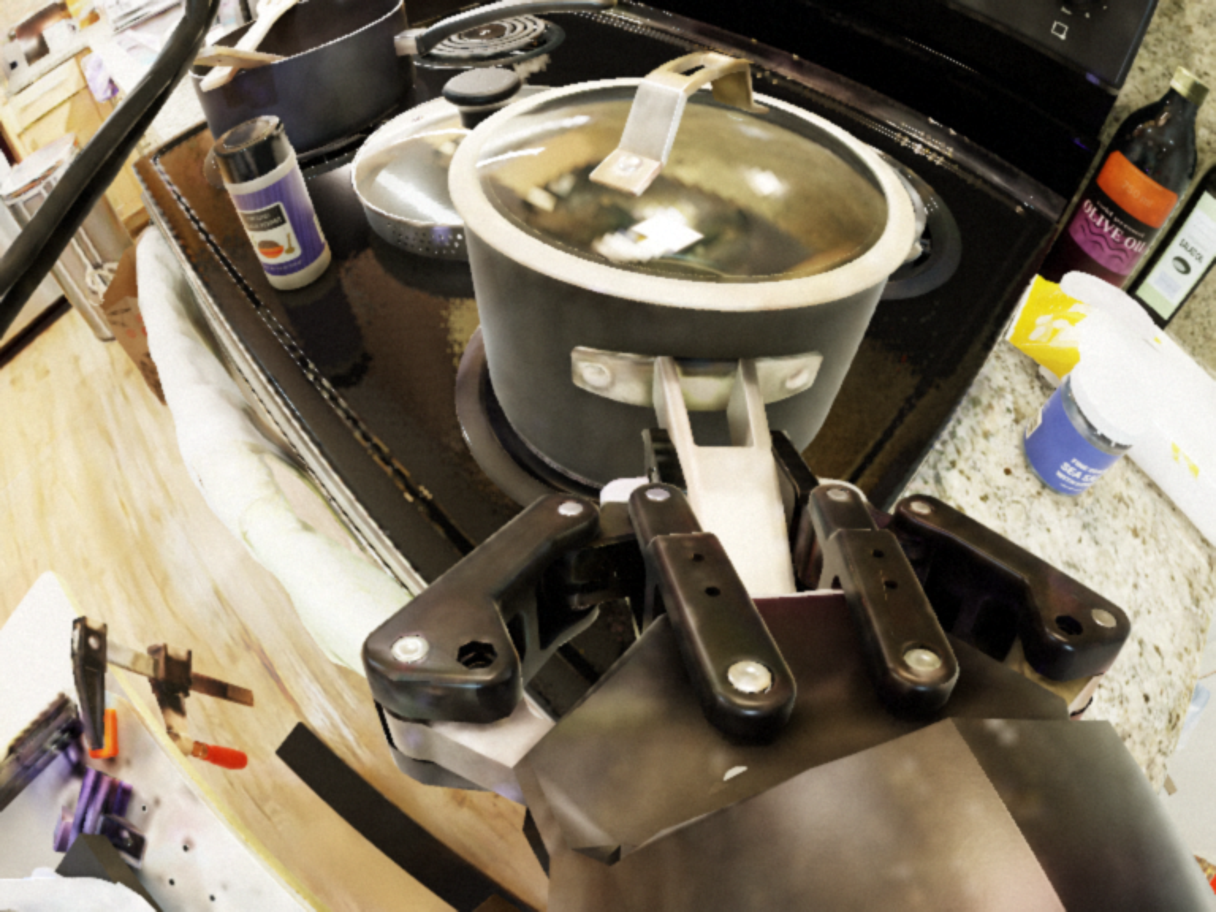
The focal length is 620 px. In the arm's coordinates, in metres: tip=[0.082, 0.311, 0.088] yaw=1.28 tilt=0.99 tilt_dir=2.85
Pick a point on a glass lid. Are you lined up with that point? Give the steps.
Glass lid: at (646, 184)
Where the gripper would land, going straight down: (672, 587)
Gap right in the image: about -0.017 m
Gap up in the image: about 0.077 m
Image right, in the arm's axes = (cos(yaw), sin(yaw)) = (cos(1.28), sin(1.28)) = (0.287, 0.958)
Image up, in the arm's axes = (-sin(yaw), cos(yaw)) = (-0.958, 0.287)
Move = gap right * image right + gap up * image up = -0.017 * (0.287, 0.958) + 0.077 * (-0.958, 0.287) = (-0.079, 0.006) m
Goal = tip + move = (0.082, 0.311) + (-0.079, 0.006) = (0.003, 0.317) m
Distance to move = sqrt((-0.079)^2 + 0.006^2) = 0.079 m
Lined up (within 0.02 m)? 0.079 >= 0.02, so no
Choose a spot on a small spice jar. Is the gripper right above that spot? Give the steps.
Small spice jar: at (300, 249)
Where the gripper would land, going straight down: (672, 587)
Gap right in the image: about -0.222 m
Gap up in the image: about 0.200 m
Image right, in the arm's axes = (cos(yaw), sin(yaw)) = (cos(1.28), sin(1.28)) = (0.287, 0.958)
Image up, in the arm's axes = (-sin(yaw), cos(yaw)) = (-0.958, 0.287)
Move = gap right * image right + gap up * image up = -0.222 * (0.287, 0.958) + 0.200 * (-0.958, 0.287) = (-0.255, -0.155) m
Goal = tip + move = (0.082, 0.311) + (-0.255, -0.155) = (-0.173, 0.156) m
Distance to move = sqrt((-0.255)^2 + (-0.155)^2) = 0.298 m
Lined up (within 0.02 m)? 0.298 >= 0.02, so no
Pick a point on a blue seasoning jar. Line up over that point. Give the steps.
Blue seasoning jar: at (1050, 434)
Where the gripper would land, going straight down: (672, 587)
Gap right in the image: about 0.263 m
Gap up in the image: about 0.097 m
Image right, in the arm's axes = (cos(yaw), sin(yaw)) = (cos(1.28), sin(1.28)) = (0.287, 0.958)
Image up, in the arm's axes = (-sin(yaw), cos(yaw)) = (-0.958, 0.287)
Move = gap right * image right + gap up * image up = 0.263 * (0.287, 0.958) + 0.097 * (-0.958, 0.287) = (-0.017, 0.280) m
Goal = tip + move = (0.082, 0.311) + (-0.017, 0.280) = (0.065, 0.591) m
Distance to move = sqrt((-0.017)^2 + 0.280^2) = 0.281 m
Lined up to begin with (within 0.02 m)? 0.281 >= 0.02, so no
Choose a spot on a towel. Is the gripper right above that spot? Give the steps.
Towel: at (236, 482)
Where the gripper would land, going straight down: (672, 587)
Gap right in the image: about -0.265 m
Gap up in the image: about 0.078 m
Image right, in the arm's axes = (cos(yaw), sin(yaw)) = (cos(1.28), sin(1.28)) = (0.287, 0.958)
Image up, in the arm's axes = (-sin(yaw), cos(yaw)) = (-0.958, 0.287)
Move = gap right * image right + gap up * image up = -0.265 * (0.287, 0.958) + 0.078 * (-0.958, 0.287) = (-0.151, -0.231) m
Goal = tip + move = (0.082, 0.311) + (-0.151, -0.231) = (-0.069, 0.080) m
Distance to move = sqrt((-0.151)^2 + (-0.231)^2) = 0.276 m
Lined up (within 0.02 m)? 0.276 >= 0.02, so no
